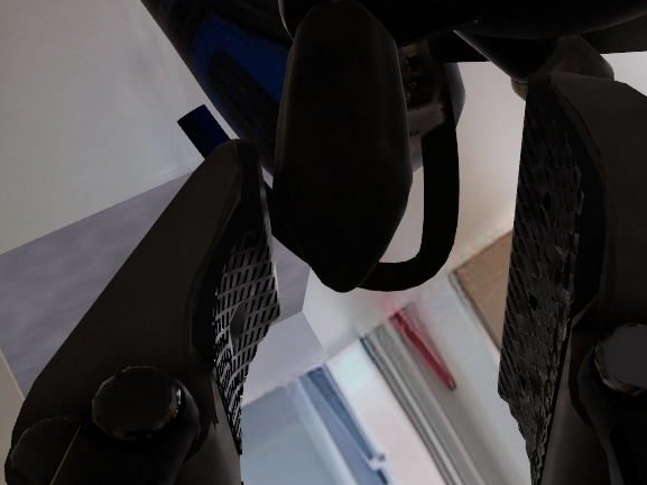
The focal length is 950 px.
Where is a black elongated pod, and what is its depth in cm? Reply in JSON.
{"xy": [317, 183], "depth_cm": 12.0}
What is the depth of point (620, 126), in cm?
9.4
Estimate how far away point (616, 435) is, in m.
0.08
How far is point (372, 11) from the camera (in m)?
0.15
